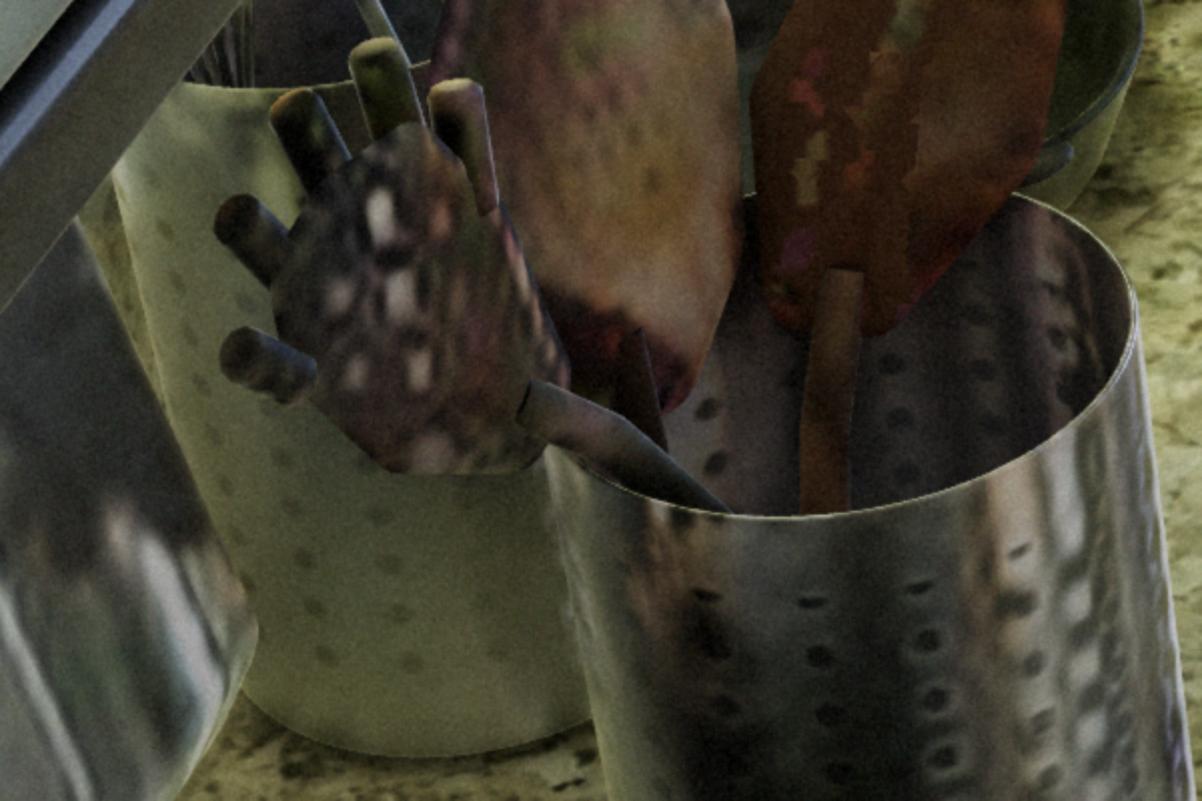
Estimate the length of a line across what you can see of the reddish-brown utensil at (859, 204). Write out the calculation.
Physical size ≈ 4.6 cm
Endpoints: (753, 151), (959, 254)
Apparent size = √((959 - 753)² + (254 - 151)²) = 230 px
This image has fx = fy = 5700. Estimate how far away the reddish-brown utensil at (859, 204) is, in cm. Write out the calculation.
Depth = focal length × physical size / apparent size = 5700 × 4.6 / 230 = 114.0 cm
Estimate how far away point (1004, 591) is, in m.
1.042
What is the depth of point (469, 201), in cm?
101.4
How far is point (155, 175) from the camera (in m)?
1.222
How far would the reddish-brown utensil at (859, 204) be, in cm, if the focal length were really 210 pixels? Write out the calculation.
Depth = focal length × physical size / apparent size = 210 × 4.6 / 230 = 4.2 cm
